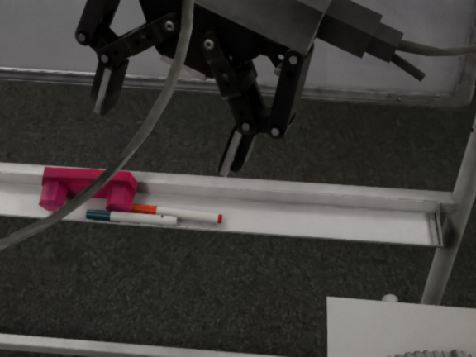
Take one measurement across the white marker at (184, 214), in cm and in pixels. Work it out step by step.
Actual size ~ 10.0 cm
Edges: (156, 211), (222, 219)
Size in the image = sqrt((222 - 156)**2 + (219 - 211)**2) = 66 px
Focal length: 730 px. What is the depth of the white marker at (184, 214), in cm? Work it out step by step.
Depth = focal length * actual size / size in the image = 730 * 10.0 / 66 = 110.6 cm
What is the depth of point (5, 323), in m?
1.76
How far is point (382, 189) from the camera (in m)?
1.11
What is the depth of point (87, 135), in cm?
230.6
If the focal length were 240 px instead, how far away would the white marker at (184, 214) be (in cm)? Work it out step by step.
Depth = focal length * actual size / size in the image = 240 * 10.0 / 66 = 36.4 cm
